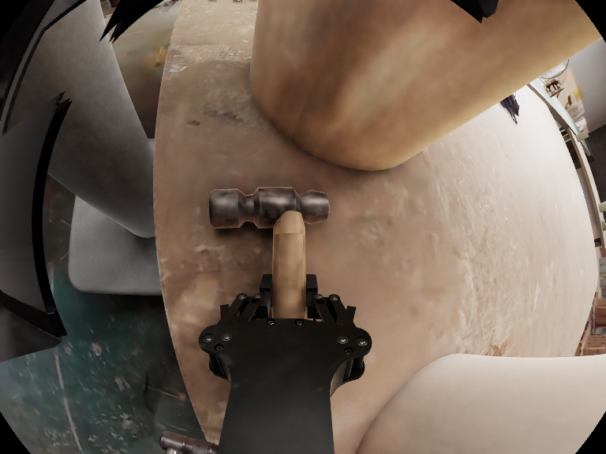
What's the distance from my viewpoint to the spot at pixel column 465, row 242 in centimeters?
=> ~27.0 cm
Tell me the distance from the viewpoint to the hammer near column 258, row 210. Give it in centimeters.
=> ~17.1 cm
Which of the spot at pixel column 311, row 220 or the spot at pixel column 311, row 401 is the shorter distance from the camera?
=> the spot at pixel column 311, row 401
